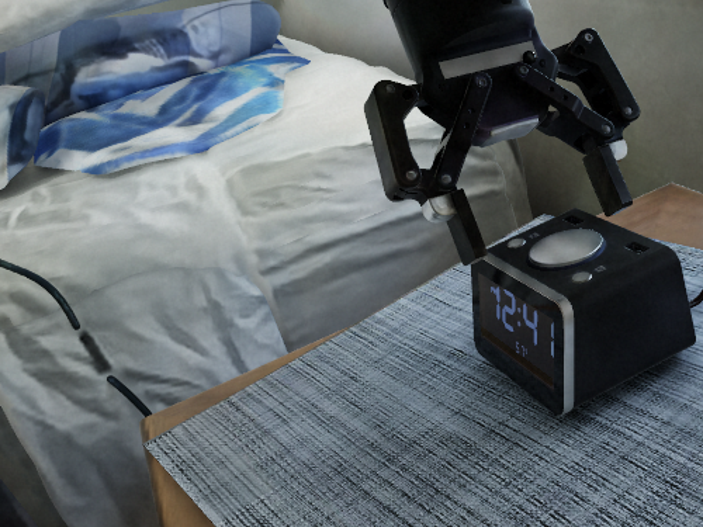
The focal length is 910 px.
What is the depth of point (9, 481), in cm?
78.0
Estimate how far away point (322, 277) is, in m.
0.836
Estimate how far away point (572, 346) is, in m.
0.436
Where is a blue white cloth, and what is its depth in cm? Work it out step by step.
Pixel: (187, 115)
Opposite edges: (46, 167), (285, 78)
Span in pixels = √((285 − 46)² + (167 − 78)²) = 255 px
Physical span ≈ 32.8 cm
Depth = focal length × physical span / span in pixels = 910 × 32.8 / 255 = 117.1 cm
